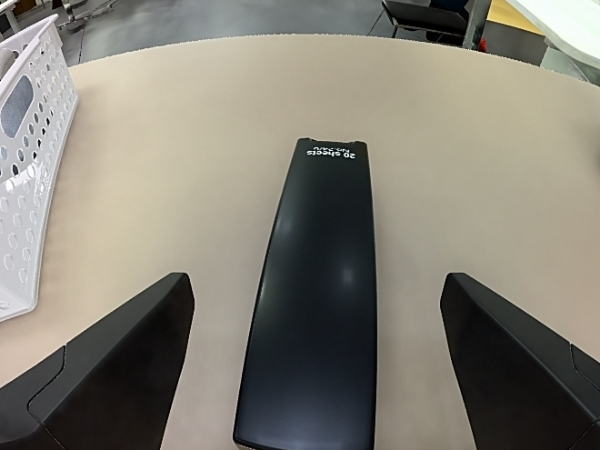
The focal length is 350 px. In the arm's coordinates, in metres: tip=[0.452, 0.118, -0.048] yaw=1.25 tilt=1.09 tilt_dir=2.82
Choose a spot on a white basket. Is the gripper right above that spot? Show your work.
White basket: pixel (9, 215)
Where the gripper would land: (317, 315)
Offset right in the picture: about -0.140 m
Offset up in the picture: about 0.041 m
Picture right, in the arm's axes = (cos(yaw), sin(yaw)) = (cos(1.25), sin(1.25)) = (0.315, 0.949)
Picture up, in the arm's axes = (-sin(yaw), cos(yaw)) = (-0.949, 0.315)
Move = offset right * picture right + offset up * picture up = -0.140 * (0.315, 0.949) + 0.041 * (-0.949, 0.315) = (-0.083, -0.120) m
Goal = tip + move = (0.452, 0.118) + (-0.083, -0.120) = (0.369, -0.002) m
Length of the move = sqrt((-0.083)^2 + (-0.120)^2) = 0.146 m
Lined up (within 0.02 m)? 0.146 >= 0.02, so no
